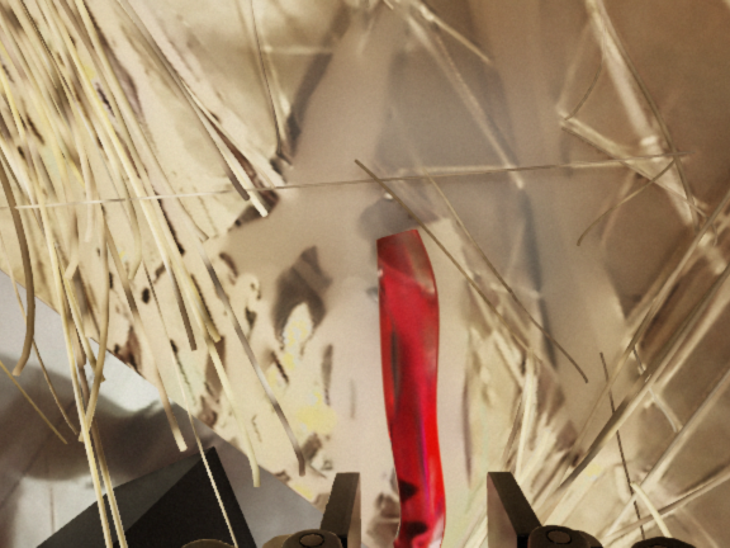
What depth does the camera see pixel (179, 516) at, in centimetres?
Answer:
It's roughly 51.9 centimetres from the lens.
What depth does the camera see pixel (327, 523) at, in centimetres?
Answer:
It's roughly 12.2 centimetres from the lens.
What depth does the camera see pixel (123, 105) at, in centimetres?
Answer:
It's roughly 22.2 centimetres from the lens.
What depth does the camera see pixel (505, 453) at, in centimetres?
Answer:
It's roughly 21.5 centimetres from the lens.
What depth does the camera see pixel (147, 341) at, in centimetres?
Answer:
It's roughly 22.5 centimetres from the lens.
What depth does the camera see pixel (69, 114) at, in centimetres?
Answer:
It's roughly 22.6 centimetres from the lens.
